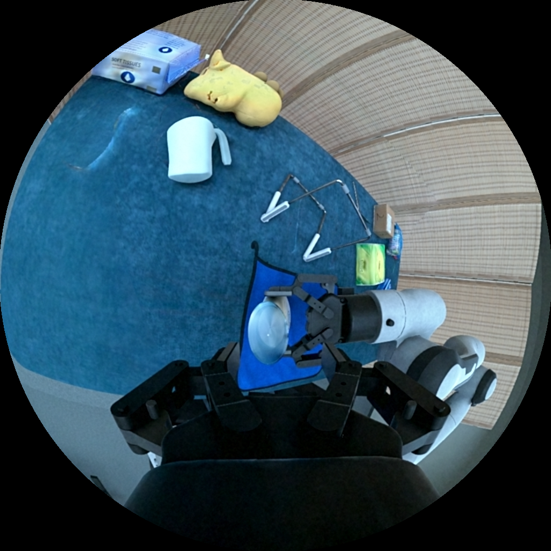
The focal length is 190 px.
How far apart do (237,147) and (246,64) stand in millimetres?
861

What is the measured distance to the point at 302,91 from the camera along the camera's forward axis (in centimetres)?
68.1

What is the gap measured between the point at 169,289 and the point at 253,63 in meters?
1.14

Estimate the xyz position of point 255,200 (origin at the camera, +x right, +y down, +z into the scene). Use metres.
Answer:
(-0.040, -0.152, 0.365)

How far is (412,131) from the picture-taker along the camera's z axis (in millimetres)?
634

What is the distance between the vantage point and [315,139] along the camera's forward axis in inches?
40.58

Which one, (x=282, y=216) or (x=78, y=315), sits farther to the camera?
(x=282, y=216)

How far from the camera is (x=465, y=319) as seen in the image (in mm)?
770

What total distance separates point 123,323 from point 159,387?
10.28 inches

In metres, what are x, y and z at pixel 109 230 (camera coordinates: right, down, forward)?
(-0.261, -0.072, 0.214)

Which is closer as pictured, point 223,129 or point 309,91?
point 223,129

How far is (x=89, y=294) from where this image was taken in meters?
0.20

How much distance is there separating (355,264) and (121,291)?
2.067 feet

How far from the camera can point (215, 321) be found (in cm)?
33.5

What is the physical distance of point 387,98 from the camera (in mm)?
535

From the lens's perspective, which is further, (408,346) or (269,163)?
(269,163)

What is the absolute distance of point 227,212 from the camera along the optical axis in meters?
0.33
